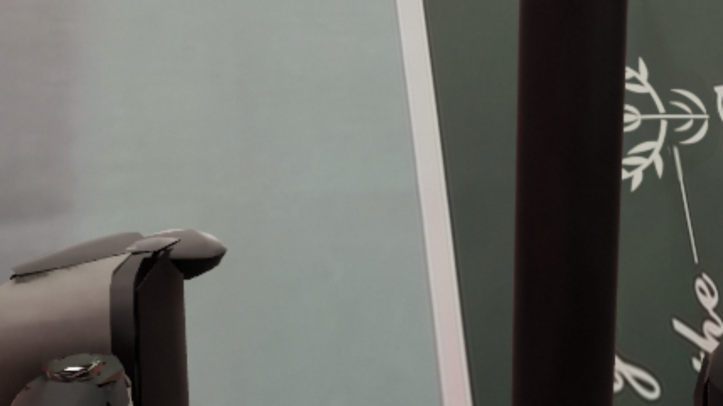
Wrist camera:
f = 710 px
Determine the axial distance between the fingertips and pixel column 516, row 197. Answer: 23 millimetres
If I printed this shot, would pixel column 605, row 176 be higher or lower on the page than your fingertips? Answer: Higher
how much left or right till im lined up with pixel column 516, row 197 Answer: Right by 14 millimetres
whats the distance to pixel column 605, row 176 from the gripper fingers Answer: 47 millimetres
